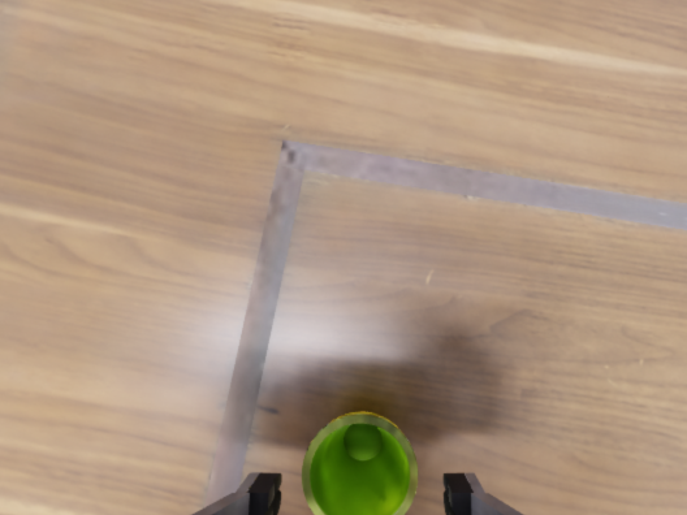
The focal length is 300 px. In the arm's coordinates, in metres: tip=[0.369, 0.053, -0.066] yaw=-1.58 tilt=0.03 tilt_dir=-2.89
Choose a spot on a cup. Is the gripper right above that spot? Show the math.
Cup: at (342, 467)
Where the gripper would land: (365, 449)
Offset right in the picture ≈ -0.012 m
Offset up in the picture ≈ -0.005 m
Picture right, in the arm's axes = (cos(yaw), sin(yaw)) = (cos(-1.58), sin(-1.58)) = (-0.009, -1.000)
Picture up, in the arm's axes = (-sin(yaw), cos(yaw)) = (1.000, -0.009)
Move = offset right × picture right + offset up × picture up = -0.012 × (-0.009, -1.000) + (-0.005) × (1.000, -0.009) = (-0.005, 0.012) m
Goal = tip + move = (0.369, 0.053) + (-0.005, 0.012) = (0.364, 0.065) m
Distance to move = √((-0.005)² + 0.012²) = 0.013 m
Lined up (within 0.02 m)? 0.013 < 0.02, so yes
